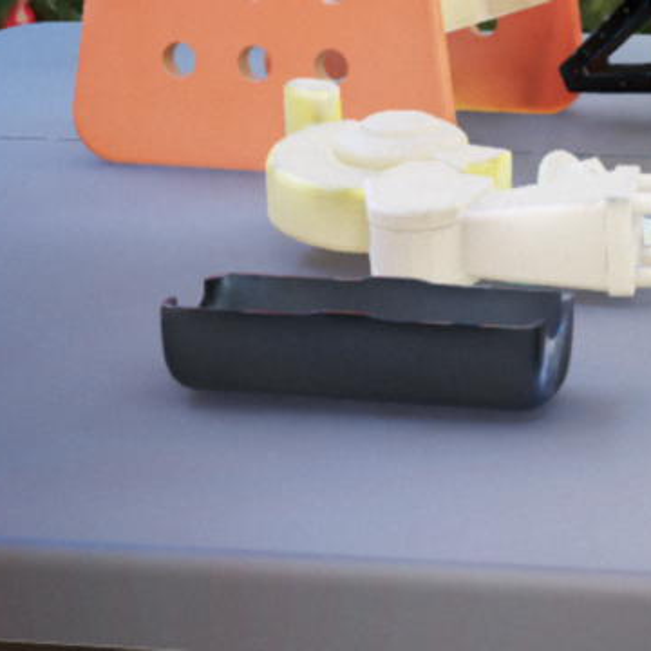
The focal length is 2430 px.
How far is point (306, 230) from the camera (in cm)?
83.2
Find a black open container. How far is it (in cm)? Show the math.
Location: (424, 357)
Endpoints: (160, 324), (571, 352)
Size in the image = sqrt((571 - 160)**2 + (352 - 324)**2) = 412 px
Physical size ~ 11.0 cm
Distance = focal length * physical size / size in the image = 2430 * 11.0 / 412 = 64.9 cm
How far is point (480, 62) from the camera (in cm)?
126.1
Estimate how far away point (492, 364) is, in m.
0.631
